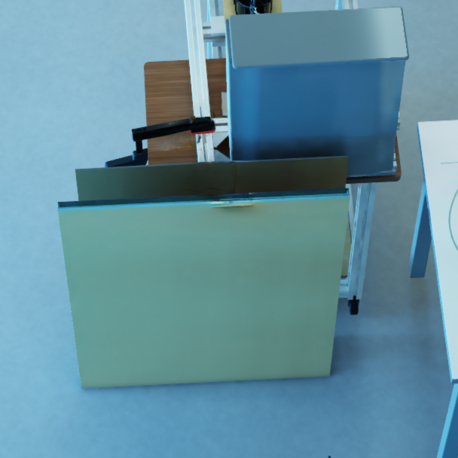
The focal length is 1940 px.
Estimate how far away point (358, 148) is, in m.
4.51
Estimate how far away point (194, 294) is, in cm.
474.6
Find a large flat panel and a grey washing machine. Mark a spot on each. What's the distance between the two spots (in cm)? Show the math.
Large flat panel: pixel (141, 280), depth: about 467.2 cm
Grey washing machine: pixel (316, 108), depth: about 436.6 cm
Offset in the image plane: about 56.8 cm
Depth offset = 467.2 - 436.6 = 30.6 cm
Straight-line distance = sqrt(offset in the image plane^2 + depth offset^2) = sqrt(56.8^2 + 30.6^2) = 64.5 cm
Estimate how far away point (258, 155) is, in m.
4.52
